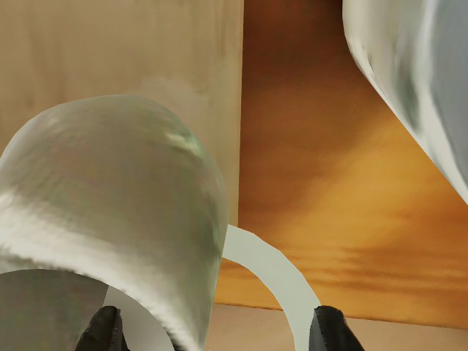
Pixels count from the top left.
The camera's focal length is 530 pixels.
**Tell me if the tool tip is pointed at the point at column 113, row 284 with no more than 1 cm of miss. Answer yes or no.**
No

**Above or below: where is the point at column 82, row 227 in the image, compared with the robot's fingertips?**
Above

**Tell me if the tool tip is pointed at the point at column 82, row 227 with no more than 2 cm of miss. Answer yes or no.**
No

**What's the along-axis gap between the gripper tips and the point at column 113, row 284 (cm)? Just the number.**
2.1

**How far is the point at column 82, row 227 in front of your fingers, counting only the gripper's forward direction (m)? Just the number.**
0.033

